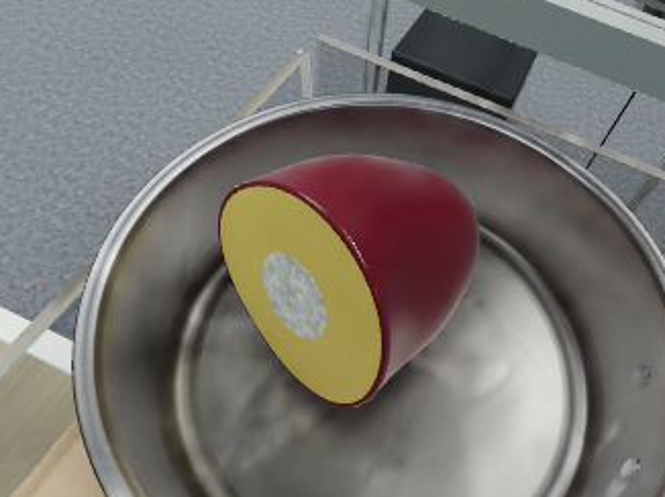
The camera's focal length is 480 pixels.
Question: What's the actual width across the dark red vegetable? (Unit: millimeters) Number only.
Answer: 45

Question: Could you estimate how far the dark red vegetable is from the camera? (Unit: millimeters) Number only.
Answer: 67

